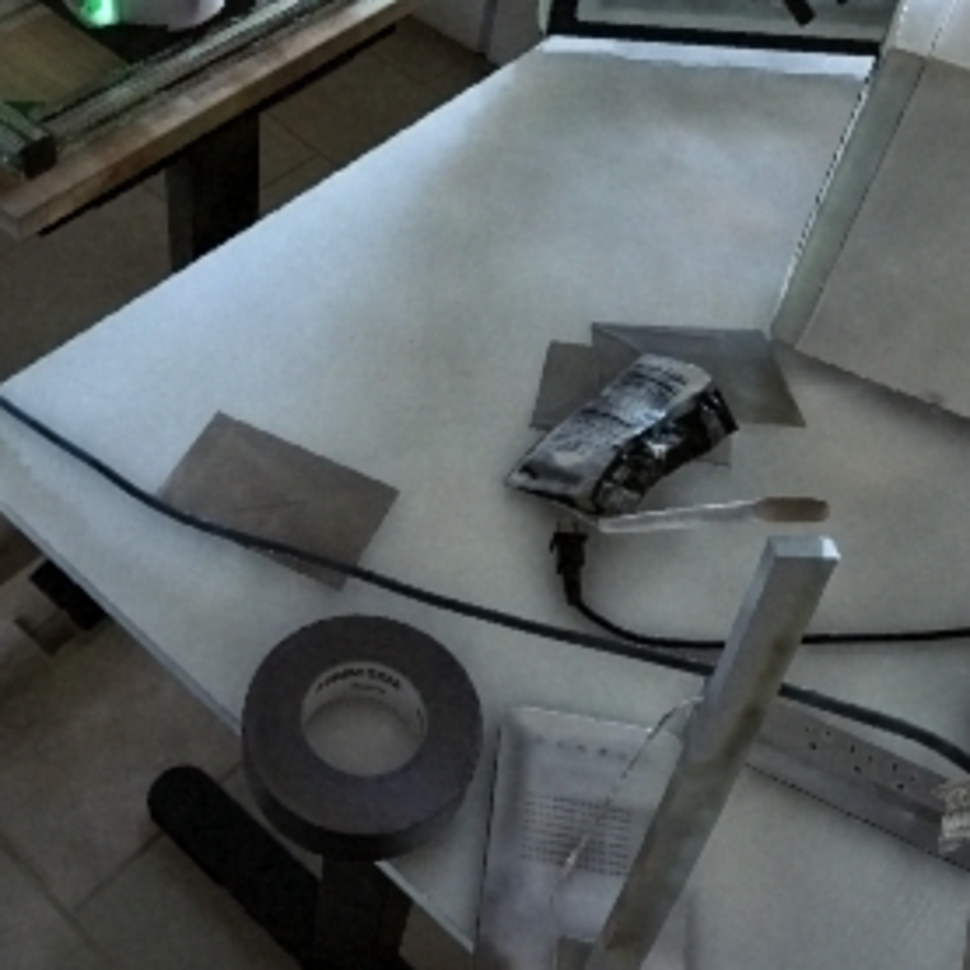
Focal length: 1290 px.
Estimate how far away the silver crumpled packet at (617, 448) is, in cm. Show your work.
Physical span ≈ 16.4 cm
Opposite edges: (553, 500), (712, 374)
Span in pixels = √((712 − 553)² + (500 − 374)²) = 203 px
Depth = focal length × physical span / span in pixels = 1290 × 16.4 / 203 = 104.2 cm
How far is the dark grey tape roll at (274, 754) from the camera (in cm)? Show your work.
Physical span ≈ 15.9 cm
Opposite edges: (362, 616), (362, 860)
Span in pixels = 860 − 616 = 244 px
Depth = focal length × physical span / span in pixels = 1290 × 15.9 / 244 = 84.1 cm
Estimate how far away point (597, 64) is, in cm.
141.2
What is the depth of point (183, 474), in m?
1.00
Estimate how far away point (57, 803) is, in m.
1.60
